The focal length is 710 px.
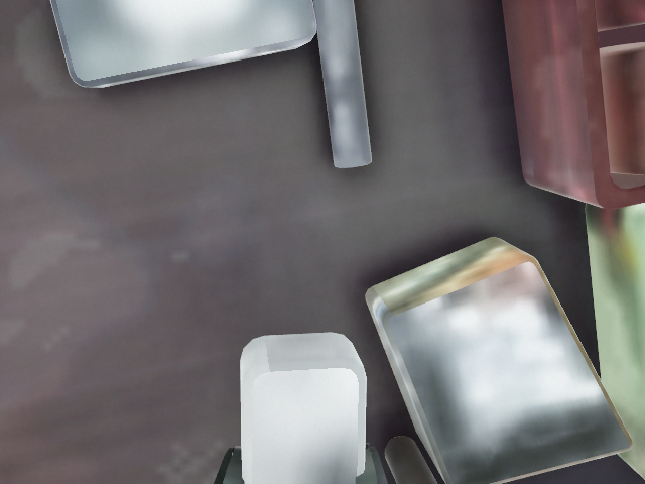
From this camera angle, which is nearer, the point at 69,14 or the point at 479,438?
the point at 69,14

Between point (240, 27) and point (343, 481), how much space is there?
4.01 inches

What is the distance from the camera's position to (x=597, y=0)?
15.6cm

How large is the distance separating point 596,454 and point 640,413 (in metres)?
0.02

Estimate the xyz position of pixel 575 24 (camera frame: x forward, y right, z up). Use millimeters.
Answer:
(150, 54, 46)

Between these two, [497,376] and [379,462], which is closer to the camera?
[379,462]

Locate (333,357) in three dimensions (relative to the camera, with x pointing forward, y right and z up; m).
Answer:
(0.107, 0.002, -0.017)

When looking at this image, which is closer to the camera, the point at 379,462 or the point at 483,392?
the point at 379,462

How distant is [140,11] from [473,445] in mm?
130

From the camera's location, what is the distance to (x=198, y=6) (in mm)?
159

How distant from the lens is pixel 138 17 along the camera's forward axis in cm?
15.8

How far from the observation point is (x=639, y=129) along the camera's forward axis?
0.15 m

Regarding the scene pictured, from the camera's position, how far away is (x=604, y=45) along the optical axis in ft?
0.62

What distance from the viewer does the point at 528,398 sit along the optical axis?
0.18 metres

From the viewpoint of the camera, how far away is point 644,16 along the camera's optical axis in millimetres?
147

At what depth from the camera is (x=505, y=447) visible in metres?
0.18

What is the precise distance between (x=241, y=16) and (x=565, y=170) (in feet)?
0.28
